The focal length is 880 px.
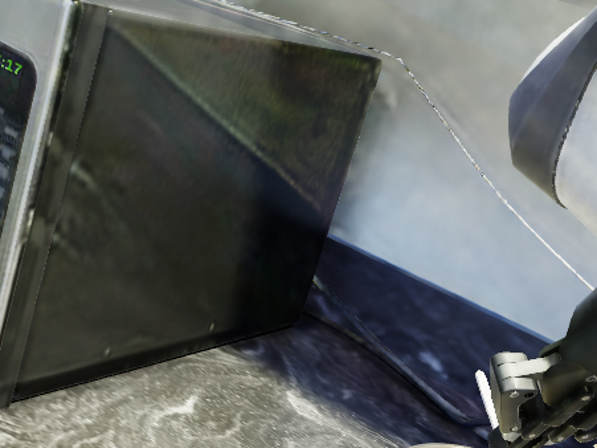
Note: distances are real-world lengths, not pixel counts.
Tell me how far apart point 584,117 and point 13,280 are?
47.8 cm

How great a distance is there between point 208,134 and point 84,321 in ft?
0.65

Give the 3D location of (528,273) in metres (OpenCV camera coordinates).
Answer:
(0.266, 0.057, 1.012)

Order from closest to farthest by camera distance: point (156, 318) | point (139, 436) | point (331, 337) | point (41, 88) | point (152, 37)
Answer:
point (41, 88)
point (152, 37)
point (139, 436)
point (156, 318)
point (331, 337)

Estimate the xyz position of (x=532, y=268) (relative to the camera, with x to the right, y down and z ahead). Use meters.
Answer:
(0.269, 0.051, 1.009)

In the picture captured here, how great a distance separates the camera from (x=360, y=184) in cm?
112.4

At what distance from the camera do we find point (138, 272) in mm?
803

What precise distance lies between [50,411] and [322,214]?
40.1cm

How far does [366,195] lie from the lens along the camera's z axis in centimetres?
112.0

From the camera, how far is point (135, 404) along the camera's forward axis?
805mm

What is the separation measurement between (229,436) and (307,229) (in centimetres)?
29.3

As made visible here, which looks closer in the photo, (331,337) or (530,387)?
(530,387)

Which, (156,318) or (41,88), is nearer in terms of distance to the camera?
(41,88)

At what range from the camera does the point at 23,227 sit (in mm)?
671

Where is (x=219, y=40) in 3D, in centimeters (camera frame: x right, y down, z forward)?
(-6.9, -16.0, 76.3)

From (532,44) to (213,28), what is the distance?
0.41 m

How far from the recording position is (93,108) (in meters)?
0.68

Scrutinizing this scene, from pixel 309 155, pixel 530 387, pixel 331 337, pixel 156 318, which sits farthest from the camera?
pixel 331 337

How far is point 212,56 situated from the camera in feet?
2.51

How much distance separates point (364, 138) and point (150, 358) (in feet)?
1.36

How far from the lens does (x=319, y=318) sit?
1127 mm

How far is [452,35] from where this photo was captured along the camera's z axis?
41.03 inches

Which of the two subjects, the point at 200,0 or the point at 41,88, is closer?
the point at 41,88
